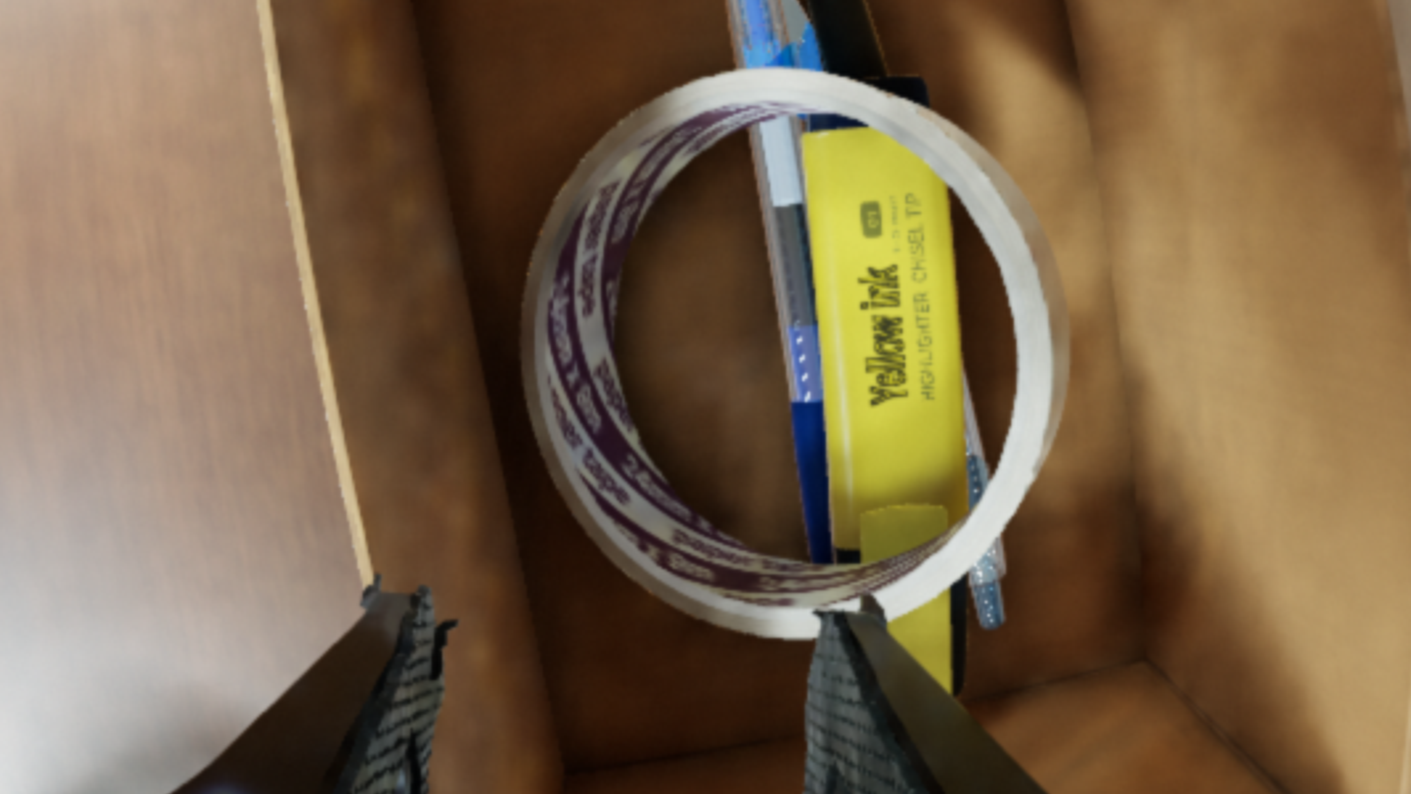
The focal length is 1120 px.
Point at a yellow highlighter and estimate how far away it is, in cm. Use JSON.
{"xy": [872, 300], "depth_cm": 18.8}
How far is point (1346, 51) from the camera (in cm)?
11.9
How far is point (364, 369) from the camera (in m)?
0.130
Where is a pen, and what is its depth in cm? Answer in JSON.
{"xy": [851, 27], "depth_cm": 19.6}
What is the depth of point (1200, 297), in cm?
17.3
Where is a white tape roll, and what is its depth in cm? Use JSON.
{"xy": [607, 480], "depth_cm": 19.5}
